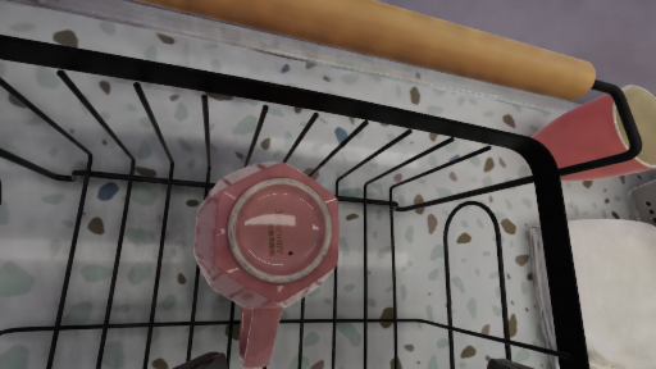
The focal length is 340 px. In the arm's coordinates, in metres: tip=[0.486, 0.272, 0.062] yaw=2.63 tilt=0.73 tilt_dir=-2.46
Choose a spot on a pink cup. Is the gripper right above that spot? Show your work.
Pink cup: at (245, 232)
Spot straight below the gripper: (271, 298)
Error right in the image ≈ -0.031 m
Error up in the image ≈ 0.040 m
Image right, in the arm's axes = (cos(yaw), sin(yaw)) = (cos(2.63), sin(2.63)) = (-0.872, 0.490)
Image up, in the arm's axes = (-sin(yaw), cos(yaw)) = (-0.490, -0.872)
Move = error right · image right + error up · image up = -0.031 · (-0.872, 0.490) + 0.040 · (-0.490, -0.872) = (0.007, -0.050) m
New position = tip + move = (0.486, 0.272) + (0.007, -0.050) = (0.493, 0.222) m
Length of the move = √(0.007² + (-0.050)²) = 0.050 m
Lined up (within 0.02 m)? 0.050 ≥ 0.02, so no
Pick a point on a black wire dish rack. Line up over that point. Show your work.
Black wire dish rack: at (296, 18)
Spot straight below the gripper: (271, 298)
Error right in the image ≈ -0.023 m, after correcting for the viewing angle (in raw pixels, the point is right of the landing spot)
Error up in the image ≈ 0.105 m
Image right, in the arm's axes = (cos(yaw), sin(yaw)) = (cos(2.63), sin(2.63)) = (-0.872, 0.490)
Image up, in the arm's axes = (-sin(yaw), cos(yaw)) = (-0.490, -0.872)
Move = error right · image right + error up · image up = -0.023 · (-0.872, 0.490) + 0.105 · (-0.490, -0.872) = (-0.031, -0.103) m
New position = tip + move = (0.486, 0.272) + (-0.031, -0.103) = (0.455, 0.169) m
Length of the move = √((-0.031)² + (-0.103)²) = 0.108 m
Lined up already (within 0.02 m)? 0.108 ≥ 0.02, so no
